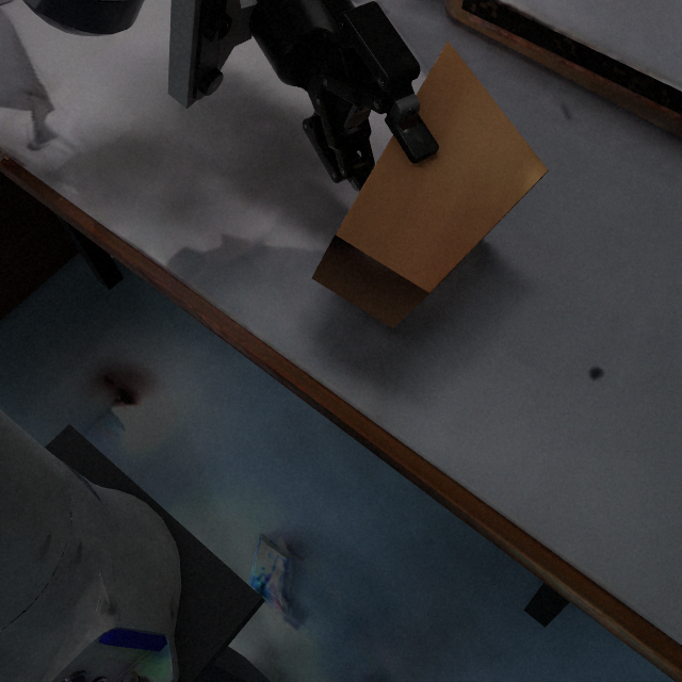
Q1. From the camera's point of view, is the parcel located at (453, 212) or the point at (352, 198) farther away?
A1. Farther: the point at (352, 198)

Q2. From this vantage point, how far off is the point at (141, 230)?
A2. Roughly 0.643 m.

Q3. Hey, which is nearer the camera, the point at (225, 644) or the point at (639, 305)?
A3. The point at (225, 644).

